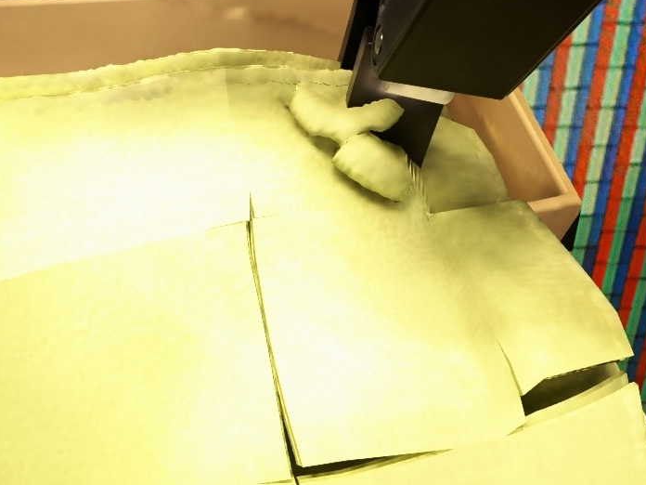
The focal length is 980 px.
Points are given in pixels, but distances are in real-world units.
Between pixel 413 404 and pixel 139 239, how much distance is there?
0.066 metres

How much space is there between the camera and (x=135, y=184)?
0.691 ft

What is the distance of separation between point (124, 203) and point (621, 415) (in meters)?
0.114

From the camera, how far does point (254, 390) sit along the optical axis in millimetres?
198

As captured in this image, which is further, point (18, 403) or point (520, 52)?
point (18, 403)

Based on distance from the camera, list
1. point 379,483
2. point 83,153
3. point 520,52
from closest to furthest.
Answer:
point 520,52
point 379,483
point 83,153

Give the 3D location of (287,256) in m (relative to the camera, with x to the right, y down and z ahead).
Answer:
(-0.008, 0.003, 0.207)

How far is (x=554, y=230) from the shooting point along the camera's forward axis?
484mm

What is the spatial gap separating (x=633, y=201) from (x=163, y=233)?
0.897 metres

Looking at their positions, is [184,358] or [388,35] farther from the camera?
[184,358]

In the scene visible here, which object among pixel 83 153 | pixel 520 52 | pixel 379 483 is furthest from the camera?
pixel 83 153

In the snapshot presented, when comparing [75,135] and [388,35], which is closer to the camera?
[388,35]

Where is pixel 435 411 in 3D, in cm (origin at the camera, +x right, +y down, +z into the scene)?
(2.3, 3.4, 19.7)

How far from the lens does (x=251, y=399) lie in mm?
198

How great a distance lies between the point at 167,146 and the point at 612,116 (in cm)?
82.2

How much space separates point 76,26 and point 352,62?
44.9 cm

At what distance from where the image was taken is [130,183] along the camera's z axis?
21.1cm

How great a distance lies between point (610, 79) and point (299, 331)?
0.809m

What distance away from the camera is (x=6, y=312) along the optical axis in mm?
210

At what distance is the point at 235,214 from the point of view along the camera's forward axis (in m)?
0.206

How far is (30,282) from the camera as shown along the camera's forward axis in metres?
0.209

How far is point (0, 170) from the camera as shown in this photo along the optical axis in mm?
211

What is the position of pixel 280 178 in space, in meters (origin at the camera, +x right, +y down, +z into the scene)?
(-0.009, -0.014, 0.213)
